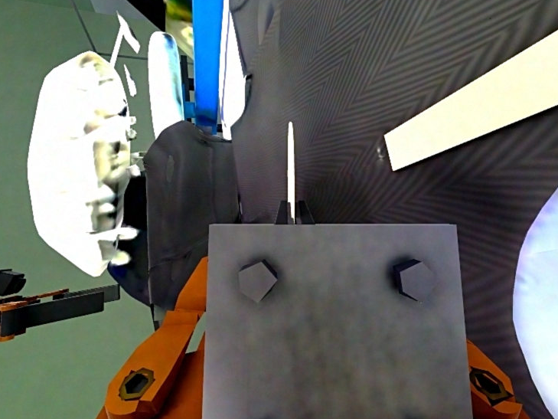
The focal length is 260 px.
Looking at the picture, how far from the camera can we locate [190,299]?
74 millimetres

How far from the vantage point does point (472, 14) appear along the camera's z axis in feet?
0.353

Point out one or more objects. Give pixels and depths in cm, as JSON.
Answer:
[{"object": "white padded board", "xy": [160, 62], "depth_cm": 65.0}, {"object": "cream oval disc", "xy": [292, 201], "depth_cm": 13.3}]

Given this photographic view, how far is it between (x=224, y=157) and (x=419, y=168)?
0.564 m

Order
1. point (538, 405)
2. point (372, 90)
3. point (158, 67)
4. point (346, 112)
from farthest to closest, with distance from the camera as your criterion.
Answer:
point (158, 67)
point (346, 112)
point (372, 90)
point (538, 405)

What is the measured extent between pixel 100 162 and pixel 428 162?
0.851 m

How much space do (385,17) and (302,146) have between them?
0.149 meters

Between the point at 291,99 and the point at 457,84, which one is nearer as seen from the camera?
the point at 457,84

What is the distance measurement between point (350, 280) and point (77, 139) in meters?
0.926

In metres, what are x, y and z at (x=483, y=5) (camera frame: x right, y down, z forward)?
(0.091, -0.091, 0.103)

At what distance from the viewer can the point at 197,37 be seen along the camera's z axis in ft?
1.992

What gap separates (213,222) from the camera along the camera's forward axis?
0.661 meters

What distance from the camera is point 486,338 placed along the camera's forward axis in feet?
0.413

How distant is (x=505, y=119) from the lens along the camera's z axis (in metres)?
0.101

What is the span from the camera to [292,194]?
0.432 ft

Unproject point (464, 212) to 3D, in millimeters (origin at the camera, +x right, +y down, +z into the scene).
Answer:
(92, 1, 126)

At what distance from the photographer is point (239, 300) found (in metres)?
0.028

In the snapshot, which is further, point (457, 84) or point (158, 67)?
point (158, 67)
